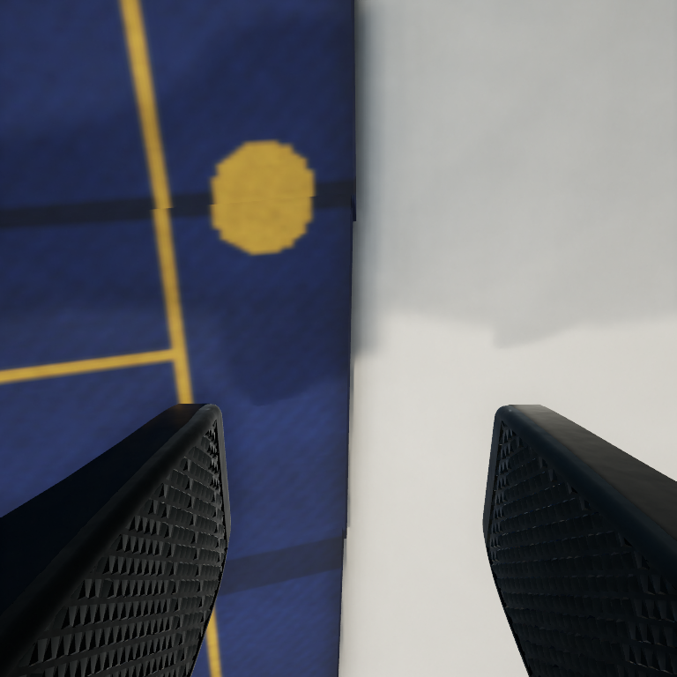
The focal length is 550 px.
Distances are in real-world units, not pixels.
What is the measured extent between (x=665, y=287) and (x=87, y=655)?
121 mm

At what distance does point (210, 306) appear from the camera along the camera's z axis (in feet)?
0.294

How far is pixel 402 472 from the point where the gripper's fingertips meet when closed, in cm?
5.0

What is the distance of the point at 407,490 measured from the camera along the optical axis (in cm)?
12.6

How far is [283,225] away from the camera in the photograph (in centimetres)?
8.8

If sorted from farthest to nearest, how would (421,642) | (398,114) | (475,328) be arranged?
(421,642), (475,328), (398,114)

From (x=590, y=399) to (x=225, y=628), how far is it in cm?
9.6

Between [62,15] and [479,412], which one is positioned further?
[479,412]

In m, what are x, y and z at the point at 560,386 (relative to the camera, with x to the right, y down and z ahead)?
(0.049, 0.011, 0.122)

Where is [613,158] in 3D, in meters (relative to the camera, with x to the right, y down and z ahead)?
(0.051, -0.033, 0.101)

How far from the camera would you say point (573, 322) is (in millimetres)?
115

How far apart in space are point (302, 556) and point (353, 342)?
0.163ft

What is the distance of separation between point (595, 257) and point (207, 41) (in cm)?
8.1

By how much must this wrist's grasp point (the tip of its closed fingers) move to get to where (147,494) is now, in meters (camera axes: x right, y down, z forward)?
(-0.019, -0.003, -0.028)

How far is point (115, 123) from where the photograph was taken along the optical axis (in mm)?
75

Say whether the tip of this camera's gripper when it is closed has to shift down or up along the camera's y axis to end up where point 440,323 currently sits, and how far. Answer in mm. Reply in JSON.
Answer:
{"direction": "up", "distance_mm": 20}

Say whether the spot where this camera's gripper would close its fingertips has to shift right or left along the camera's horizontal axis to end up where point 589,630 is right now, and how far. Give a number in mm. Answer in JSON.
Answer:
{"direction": "right", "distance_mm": 20}

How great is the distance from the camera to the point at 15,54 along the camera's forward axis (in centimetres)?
6.8

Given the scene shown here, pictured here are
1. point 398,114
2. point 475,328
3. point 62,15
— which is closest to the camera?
point 62,15

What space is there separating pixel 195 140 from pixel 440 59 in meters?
0.041

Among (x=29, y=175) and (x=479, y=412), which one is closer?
(x=29, y=175)

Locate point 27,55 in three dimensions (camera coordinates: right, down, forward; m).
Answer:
(-0.039, -0.035, 0.069)

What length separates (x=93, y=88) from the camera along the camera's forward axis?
7.2 centimetres

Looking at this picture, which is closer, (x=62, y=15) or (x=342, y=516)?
(x=62, y=15)

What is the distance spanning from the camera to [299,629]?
0.129 metres

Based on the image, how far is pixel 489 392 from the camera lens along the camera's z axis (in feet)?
0.389

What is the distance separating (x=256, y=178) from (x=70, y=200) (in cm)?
2.6
